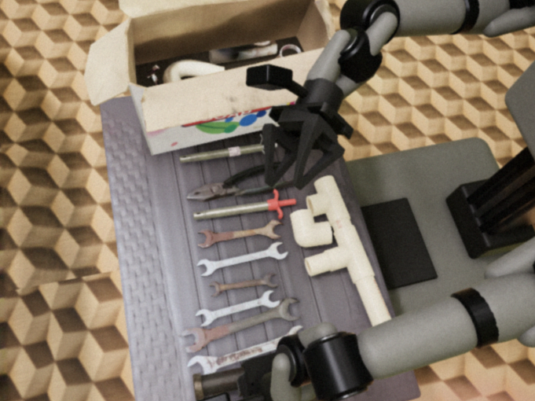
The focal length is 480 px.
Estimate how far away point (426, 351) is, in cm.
50.4
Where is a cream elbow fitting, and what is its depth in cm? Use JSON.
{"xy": [314, 232], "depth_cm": 80.4}
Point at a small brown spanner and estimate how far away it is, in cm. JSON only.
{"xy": [258, 281], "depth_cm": 79.4}
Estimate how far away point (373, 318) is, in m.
0.766
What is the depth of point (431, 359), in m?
0.509
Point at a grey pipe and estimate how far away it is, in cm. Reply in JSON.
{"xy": [247, 52], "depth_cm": 85.6}
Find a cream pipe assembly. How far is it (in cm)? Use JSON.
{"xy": [368, 292], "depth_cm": 77.7}
